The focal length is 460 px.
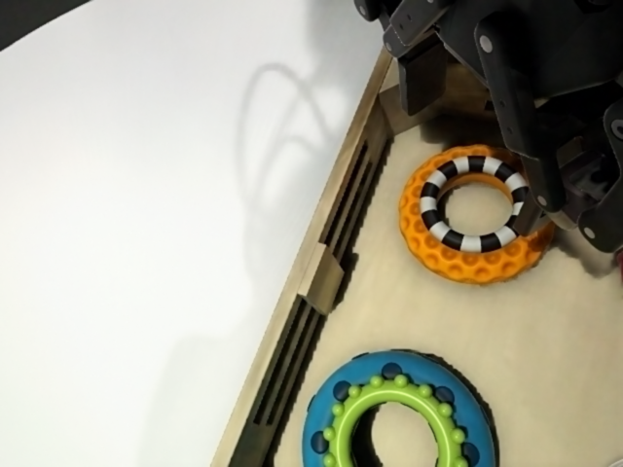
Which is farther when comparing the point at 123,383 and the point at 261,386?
the point at 123,383

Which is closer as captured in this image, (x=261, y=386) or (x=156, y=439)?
(x=261, y=386)

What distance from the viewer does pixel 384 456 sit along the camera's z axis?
250 mm

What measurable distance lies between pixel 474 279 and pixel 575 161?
0.118 metres

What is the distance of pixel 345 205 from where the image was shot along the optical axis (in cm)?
27.8

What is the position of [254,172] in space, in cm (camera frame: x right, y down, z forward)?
(-4.2, -4.5, 34.4)

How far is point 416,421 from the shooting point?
0.253m

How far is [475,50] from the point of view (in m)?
0.142

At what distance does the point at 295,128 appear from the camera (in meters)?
0.350

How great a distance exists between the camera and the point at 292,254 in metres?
0.312

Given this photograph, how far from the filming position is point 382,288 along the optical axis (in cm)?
28.5

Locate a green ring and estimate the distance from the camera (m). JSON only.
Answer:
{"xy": [362, 394], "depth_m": 0.230}

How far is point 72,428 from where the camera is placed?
30.5 cm

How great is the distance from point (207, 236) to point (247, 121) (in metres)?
0.099

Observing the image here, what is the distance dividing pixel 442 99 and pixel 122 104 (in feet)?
0.900

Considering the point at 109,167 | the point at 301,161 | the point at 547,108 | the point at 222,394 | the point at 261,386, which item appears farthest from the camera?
the point at 109,167

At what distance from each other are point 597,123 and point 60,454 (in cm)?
34.6

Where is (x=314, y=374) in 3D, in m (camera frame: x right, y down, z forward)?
(0.002, 0.084, 0.276)
